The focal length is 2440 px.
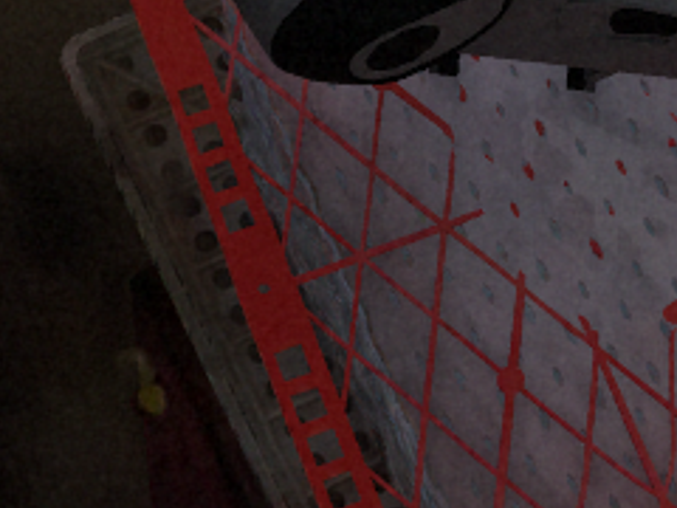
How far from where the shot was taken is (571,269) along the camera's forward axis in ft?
3.819

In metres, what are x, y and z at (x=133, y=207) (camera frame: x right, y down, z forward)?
(-0.116, -0.026, 1.394)

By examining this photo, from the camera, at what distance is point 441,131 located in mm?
1193

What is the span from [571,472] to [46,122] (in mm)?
681

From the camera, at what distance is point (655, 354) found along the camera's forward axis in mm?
1149

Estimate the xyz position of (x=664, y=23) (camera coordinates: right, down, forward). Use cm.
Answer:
(14.2, -10.0, 105.5)

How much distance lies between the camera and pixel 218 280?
1380mm

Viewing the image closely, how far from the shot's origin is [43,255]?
5.502 feet

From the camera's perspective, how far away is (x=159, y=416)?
1.628 metres

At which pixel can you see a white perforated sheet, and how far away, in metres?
(616, 190), 1.175 metres

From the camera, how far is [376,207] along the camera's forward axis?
118.6cm

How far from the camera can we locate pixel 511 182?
1.181 metres
